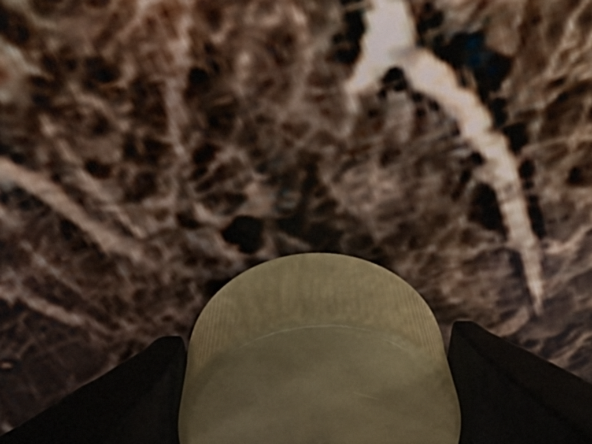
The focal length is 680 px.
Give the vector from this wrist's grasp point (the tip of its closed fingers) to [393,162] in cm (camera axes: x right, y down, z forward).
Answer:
(1.1, -2.8, 1.0)

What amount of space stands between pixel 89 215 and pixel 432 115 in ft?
0.163

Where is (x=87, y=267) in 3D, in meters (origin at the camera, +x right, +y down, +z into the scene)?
(-0.031, 0.007, 0.100)

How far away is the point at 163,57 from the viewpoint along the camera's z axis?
0.086 m

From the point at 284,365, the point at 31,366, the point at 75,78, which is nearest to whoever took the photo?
the point at 284,365

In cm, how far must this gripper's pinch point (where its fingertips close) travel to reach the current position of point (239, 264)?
2.5

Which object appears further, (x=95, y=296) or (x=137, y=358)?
(x=95, y=296)

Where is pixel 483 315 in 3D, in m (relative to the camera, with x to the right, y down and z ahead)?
(0.029, 0.014, 0.105)

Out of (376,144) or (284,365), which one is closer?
(284,365)

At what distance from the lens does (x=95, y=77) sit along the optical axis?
0.285 ft

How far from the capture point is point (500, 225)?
9.7cm

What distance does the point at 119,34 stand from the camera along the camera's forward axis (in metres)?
0.084

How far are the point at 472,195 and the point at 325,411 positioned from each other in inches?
1.66

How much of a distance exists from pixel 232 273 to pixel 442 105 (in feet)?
0.127

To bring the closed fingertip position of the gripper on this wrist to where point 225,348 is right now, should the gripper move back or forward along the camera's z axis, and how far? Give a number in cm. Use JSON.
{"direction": "back", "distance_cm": 1.8}

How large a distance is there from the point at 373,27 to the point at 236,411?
0.049 meters

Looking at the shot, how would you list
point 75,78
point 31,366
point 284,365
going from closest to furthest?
point 284,365 → point 75,78 → point 31,366

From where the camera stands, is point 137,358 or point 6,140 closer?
point 137,358

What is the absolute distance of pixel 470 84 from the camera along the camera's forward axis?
8.7 cm

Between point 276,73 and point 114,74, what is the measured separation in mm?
21

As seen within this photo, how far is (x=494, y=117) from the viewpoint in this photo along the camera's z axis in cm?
9.0

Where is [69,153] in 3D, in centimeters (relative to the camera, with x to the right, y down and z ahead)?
(-3.1, -0.9, 9.2)

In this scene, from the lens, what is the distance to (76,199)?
9.5 cm

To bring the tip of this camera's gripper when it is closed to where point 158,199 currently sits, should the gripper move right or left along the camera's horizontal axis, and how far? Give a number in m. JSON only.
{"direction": "left", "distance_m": 0.022}

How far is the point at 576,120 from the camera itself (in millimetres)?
90

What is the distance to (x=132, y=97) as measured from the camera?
0.088 meters
